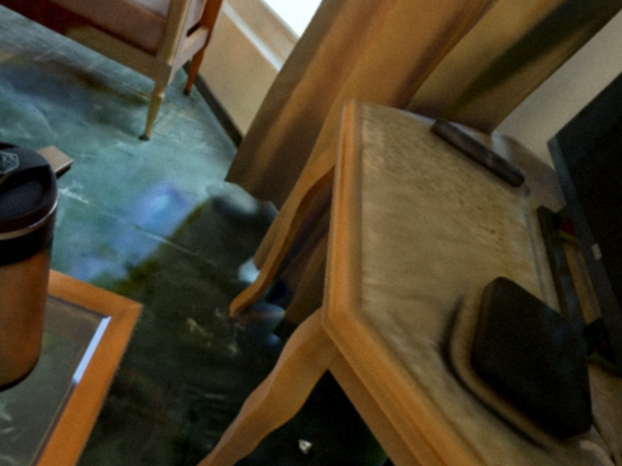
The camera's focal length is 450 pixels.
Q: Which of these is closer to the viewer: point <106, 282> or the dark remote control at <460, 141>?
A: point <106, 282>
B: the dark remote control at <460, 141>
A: B
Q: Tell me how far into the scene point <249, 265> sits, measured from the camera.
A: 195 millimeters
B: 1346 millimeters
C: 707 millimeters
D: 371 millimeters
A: B
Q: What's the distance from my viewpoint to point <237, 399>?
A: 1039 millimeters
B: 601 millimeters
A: A
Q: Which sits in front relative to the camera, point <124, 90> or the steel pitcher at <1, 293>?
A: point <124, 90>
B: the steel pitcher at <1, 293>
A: B
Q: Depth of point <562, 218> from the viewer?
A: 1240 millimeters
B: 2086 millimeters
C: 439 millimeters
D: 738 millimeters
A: D
